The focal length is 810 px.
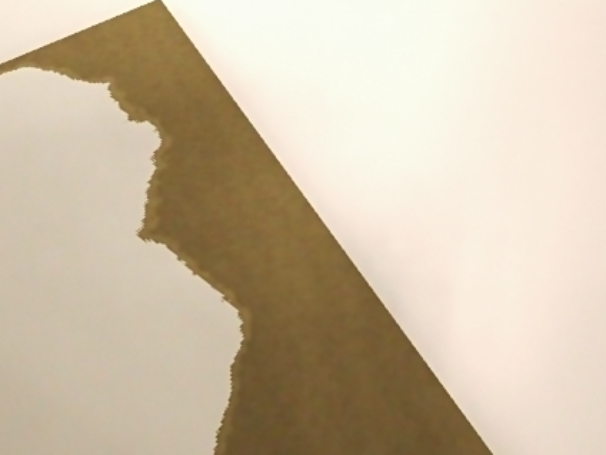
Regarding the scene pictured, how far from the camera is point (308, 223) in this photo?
8.47 inches

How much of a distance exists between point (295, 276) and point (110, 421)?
5.6cm

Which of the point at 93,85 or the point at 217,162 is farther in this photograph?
the point at 93,85

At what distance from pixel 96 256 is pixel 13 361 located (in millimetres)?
34

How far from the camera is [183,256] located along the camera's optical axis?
21.2cm

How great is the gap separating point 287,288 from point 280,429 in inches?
1.44

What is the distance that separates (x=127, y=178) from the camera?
230mm

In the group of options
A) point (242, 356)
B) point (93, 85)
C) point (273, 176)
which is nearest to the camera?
point (242, 356)

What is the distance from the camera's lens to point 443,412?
0.182m

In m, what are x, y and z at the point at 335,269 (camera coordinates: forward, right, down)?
(0.206, 0.008, 0.011)

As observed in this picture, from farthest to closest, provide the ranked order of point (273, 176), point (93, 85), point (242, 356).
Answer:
point (93, 85), point (273, 176), point (242, 356)

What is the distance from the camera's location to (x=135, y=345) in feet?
0.649

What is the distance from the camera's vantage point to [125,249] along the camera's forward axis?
0.215m

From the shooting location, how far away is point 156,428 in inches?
7.28

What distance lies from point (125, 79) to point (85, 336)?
0.302 feet

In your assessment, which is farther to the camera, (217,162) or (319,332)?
(217,162)

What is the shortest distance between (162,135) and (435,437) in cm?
11.7

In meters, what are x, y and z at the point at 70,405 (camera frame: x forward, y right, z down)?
(0.190, -0.054, 0.041)

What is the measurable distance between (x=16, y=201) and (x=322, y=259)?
90 millimetres

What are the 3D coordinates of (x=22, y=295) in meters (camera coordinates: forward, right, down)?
(0.209, -0.073, 0.018)

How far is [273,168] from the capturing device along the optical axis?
0.747 feet

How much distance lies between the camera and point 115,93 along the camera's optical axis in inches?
9.89

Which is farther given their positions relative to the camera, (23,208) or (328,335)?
(23,208)
